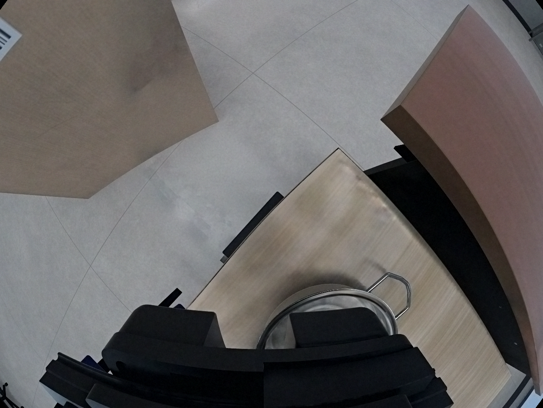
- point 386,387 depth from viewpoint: 24 mm.
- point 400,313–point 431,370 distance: 134 mm.
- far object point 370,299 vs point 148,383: Point 370,299.
